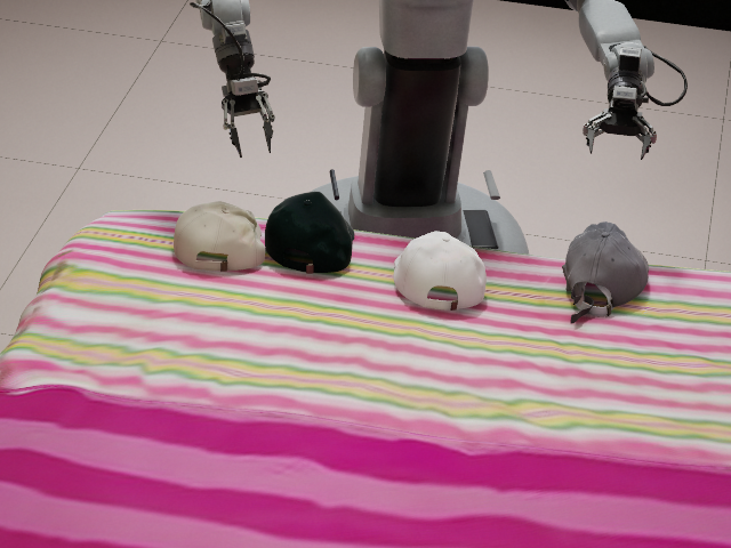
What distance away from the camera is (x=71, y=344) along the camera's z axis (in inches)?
165.91

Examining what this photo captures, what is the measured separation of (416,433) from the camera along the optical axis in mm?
4023

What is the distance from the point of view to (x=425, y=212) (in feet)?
16.542

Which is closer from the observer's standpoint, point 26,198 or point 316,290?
point 316,290

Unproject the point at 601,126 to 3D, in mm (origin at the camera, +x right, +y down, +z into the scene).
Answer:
(469, -294, 4561)

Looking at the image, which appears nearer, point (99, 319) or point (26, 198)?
point (99, 319)

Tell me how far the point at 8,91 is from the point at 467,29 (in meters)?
1.898

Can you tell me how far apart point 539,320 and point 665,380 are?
0.306m

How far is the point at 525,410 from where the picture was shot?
408.8 centimetres

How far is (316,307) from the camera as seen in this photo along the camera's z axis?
14.303ft

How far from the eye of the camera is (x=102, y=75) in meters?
6.322

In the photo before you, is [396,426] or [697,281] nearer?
[396,426]

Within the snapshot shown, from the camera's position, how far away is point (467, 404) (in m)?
4.100

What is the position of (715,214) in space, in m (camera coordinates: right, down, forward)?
(0.893, -0.153, 5.857)

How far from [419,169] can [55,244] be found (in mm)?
1044

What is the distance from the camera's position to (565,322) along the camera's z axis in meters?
4.376

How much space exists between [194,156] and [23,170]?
1.457ft
